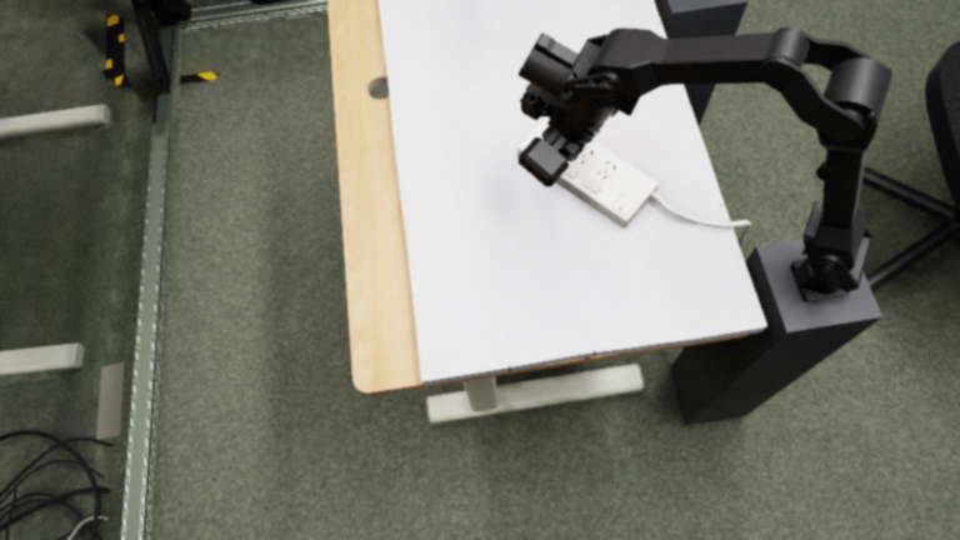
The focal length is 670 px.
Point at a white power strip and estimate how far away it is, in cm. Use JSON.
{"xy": [600, 176], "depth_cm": 105.7}
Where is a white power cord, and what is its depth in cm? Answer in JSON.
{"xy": [663, 203], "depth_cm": 104.2}
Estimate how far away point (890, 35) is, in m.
1.999
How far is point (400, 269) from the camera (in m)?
1.060
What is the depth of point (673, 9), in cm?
122.8
